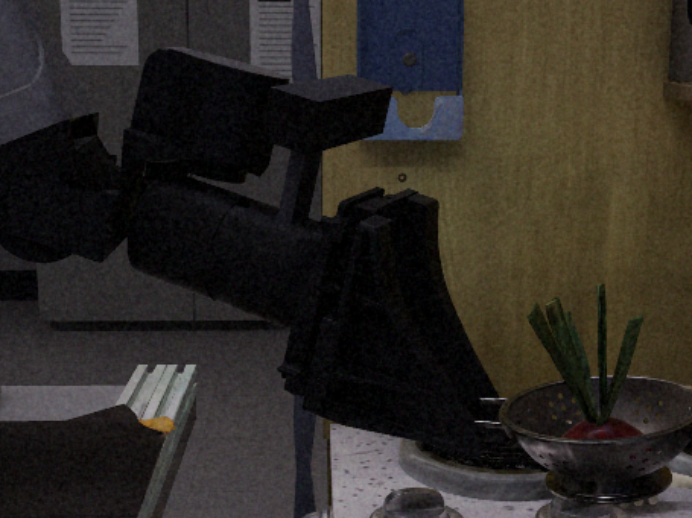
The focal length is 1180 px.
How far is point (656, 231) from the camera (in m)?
0.819
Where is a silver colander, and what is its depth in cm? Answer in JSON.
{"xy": [598, 480], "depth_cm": 53.4}
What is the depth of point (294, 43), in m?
0.842
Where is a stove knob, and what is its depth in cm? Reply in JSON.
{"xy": [429, 511], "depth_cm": 65.6}
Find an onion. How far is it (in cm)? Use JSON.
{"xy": [563, 344], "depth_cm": 54.8}
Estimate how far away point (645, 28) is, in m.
0.792
